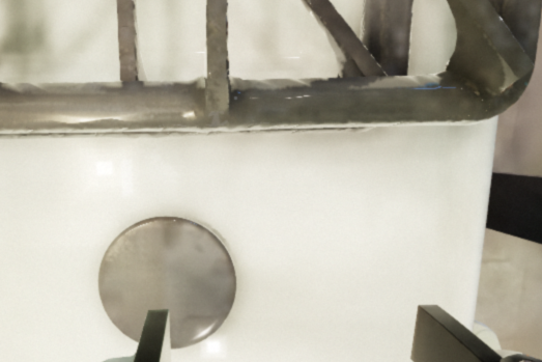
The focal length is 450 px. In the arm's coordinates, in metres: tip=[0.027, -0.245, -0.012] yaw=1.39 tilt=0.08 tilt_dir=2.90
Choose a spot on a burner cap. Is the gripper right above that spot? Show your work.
Burner cap: pixel (134, 279)
Where the gripper would land: (263, 275)
Offset right in the picture ≈ -0.063 m
Offset up in the picture ≈ 0.002 m
Picture right, in the arm's axes = (cos(yaw), sin(yaw)) = (cos(1.39), sin(1.39)) = (0.180, 0.984)
Picture up, in the arm's axes = (-sin(yaw), cos(yaw)) = (-0.984, 0.180)
Move = offset right × picture right + offset up × picture up = -0.063 × (0.180, 0.984) + 0.002 × (-0.984, 0.180) = (-0.013, -0.062) m
New position = tip + move = (0.027, -0.245) + (-0.013, -0.062) = (0.014, -0.307) m
Length of the move = √((-0.013)² + (-0.062)²) = 0.063 m
Lined up (within 0.02 m)? 0.063 ≥ 0.02, so no
